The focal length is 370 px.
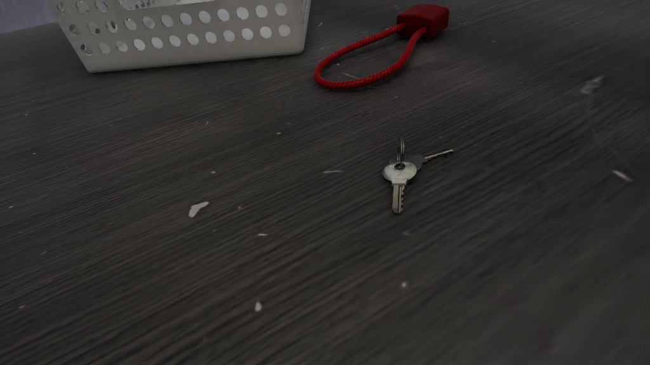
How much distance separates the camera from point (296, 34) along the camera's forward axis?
29.7 cm

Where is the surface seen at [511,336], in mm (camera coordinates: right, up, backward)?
(55, -45, -108)

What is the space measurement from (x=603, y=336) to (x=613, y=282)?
21 millimetres

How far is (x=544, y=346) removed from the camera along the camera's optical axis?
0.344 ft

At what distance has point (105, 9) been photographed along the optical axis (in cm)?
55.4

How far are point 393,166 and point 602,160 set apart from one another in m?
0.093

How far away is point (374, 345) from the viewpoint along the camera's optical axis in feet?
0.360

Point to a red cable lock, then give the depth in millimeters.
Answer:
[432,18], 293 millimeters

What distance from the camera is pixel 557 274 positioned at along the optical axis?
0.123 metres

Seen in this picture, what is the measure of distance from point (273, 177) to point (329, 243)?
0.053 meters

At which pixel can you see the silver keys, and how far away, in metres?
(397,177), 0.166 metres

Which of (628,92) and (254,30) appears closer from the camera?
(628,92)

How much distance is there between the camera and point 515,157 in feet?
0.570

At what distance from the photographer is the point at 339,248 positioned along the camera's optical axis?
14.1cm

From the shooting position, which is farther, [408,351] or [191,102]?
[191,102]

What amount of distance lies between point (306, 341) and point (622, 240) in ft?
0.379

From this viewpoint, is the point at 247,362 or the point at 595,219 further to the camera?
the point at 595,219

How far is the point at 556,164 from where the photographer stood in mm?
167

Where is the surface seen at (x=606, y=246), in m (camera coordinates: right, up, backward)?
(0.099, -0.022, -0.130)
